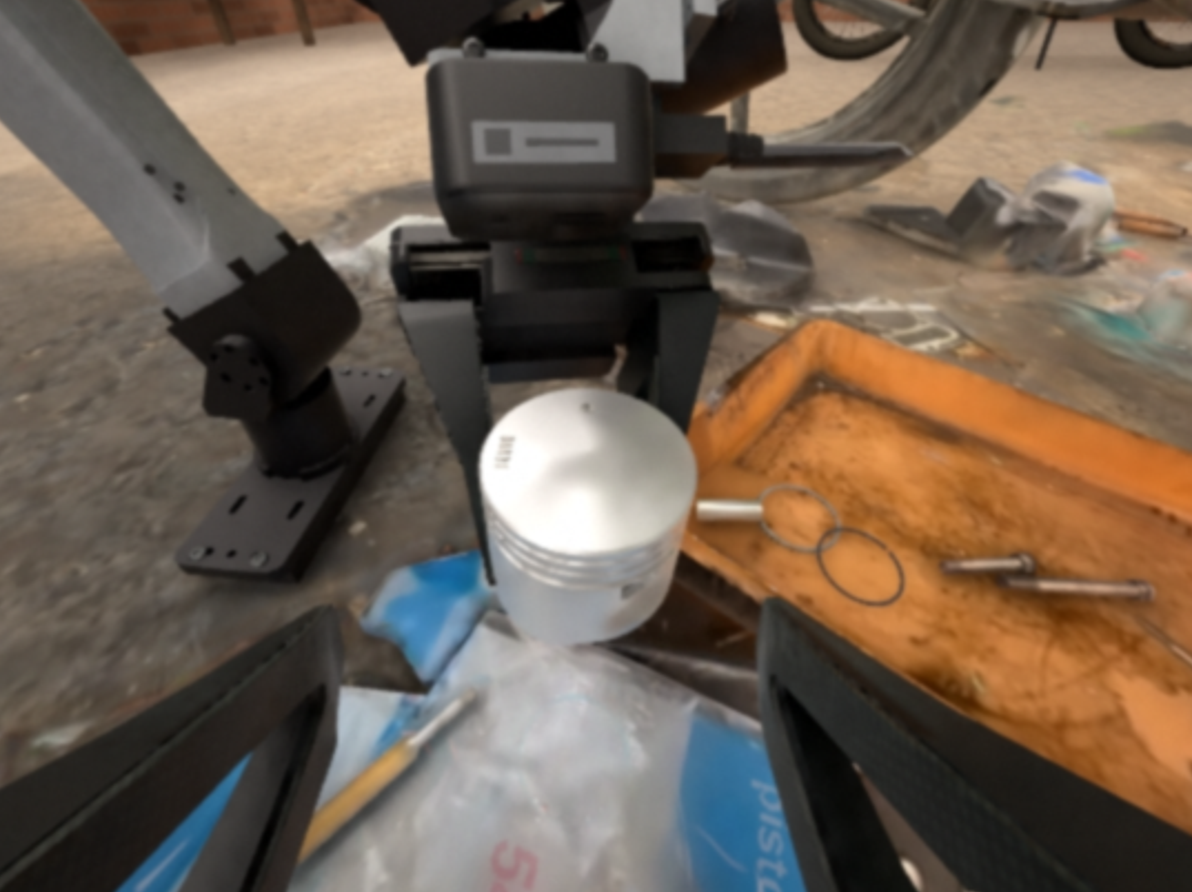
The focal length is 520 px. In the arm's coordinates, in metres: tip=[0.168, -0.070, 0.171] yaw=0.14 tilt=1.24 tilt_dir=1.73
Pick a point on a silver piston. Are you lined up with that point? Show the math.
Silver piston: pixel (604, 504)
Going straight down, the gripper lands at: (573, 868)
Offset right in the picture ~ 0.011 m
Offset up in the picture ~ 0.030 m
Picture right, in the arm's axes = (cos(yaw), sin(yaw)) = (cos(0.14), sin(0.14)) = (0.990, 0.140)
Picture up, in the arm's axes = (-sin(yaw), cos(yaw)) = (-0.140, 0.990)
Move = offset right * picture right + offset up * picture up = 0.011 * (0.990, 0.140) + 0.030 * (-0.140, 0.990) = (0.007, 0.031) m
Goal = tip + move = (0.168, -0.070) + (0.007, 0.031) = (0.175, -0.039) m
Length of the move = sqrt(0.007**2 + 0.031**2) = 0.032 m
Lined up (within 0.02 m)? 0.032 >= 0.02, so no
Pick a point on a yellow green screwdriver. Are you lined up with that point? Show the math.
Yellow green screwdriver: pixel (345, 802)
Going straight down, the gripper lands at: (573, 868)
Offset right in the picture ~ -0.095 m
Offset up in the picture ~ 0.021 m
Picture right, in the arm's axes = (cos(yaw), sin(yaw)) = (cos(0.14), sin(0.14)) = (0.990, 0.140)
Picture up, in the arm's axes = (-sin(yaw), cos(yaw)) = (-0.140, 0.990)
Move = offset right * picture right + offset up * picture up = -0.095 * (0.990, 0.140) + 0.021 * (-0.140, 0.990) = (-0.097, 0.007) m
Goal = tip + move = (0.168, -0.070) + (-0.097, 0.007) = (0.071, -0.063) m
Length of the move = sqrt((-0.097)**2 + 0.007**2) = 0.097 m
Lined up (within 0.02 m)? 0.097 >= 0.02, so no
